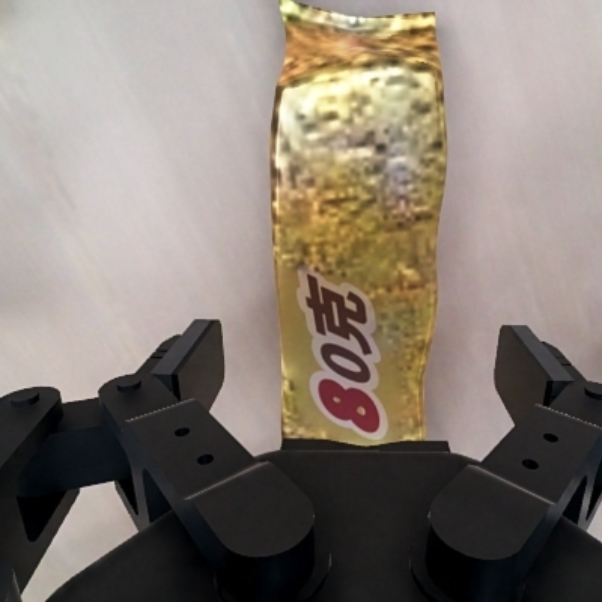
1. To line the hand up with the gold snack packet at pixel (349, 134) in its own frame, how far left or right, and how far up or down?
left by 0.003 m, up by 0.063 m
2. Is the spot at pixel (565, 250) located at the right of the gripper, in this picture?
yes
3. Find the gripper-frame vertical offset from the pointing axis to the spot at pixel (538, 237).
up by 0.021 m
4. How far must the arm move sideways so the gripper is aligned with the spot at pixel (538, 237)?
right by 0.077 m
